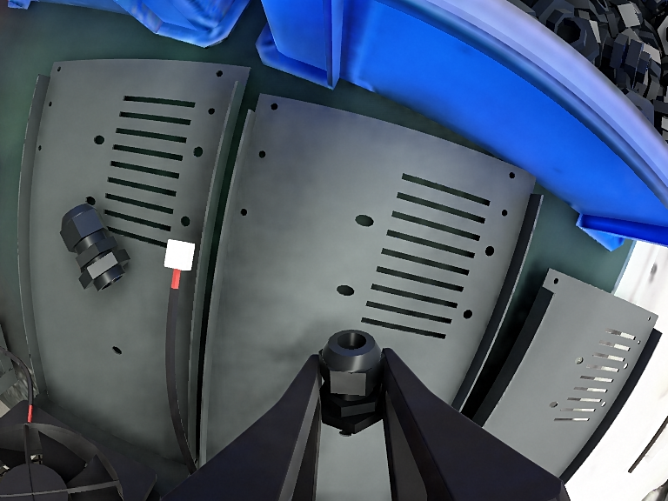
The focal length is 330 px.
Which of the grey metal panel at pixel (506,415) and the black cable gland at pixel (346,403) is at the greater distance from the camera? Reply in plain English.
the grey metal panel
How far would I have to move to get from the spot at (529,124) to the black cable gland at pixel (346,403) in a straight line? Reply in plain English.
It comes to 9.8cm.
please estimate depth for the spot at (481,251)
Reply in plain English.
About 11.9cm from the camera.
Measure the straight-line distance from the grey metal panel at pixel (506,415) to the spot at (307,196). Reply in plain English.
About 13.6cm apart.
Which is closer to where the photo was taken from, the spot at (237,34) or the spot at (542,415)? Reply in plain English.
The spot at (237,34) is in front.
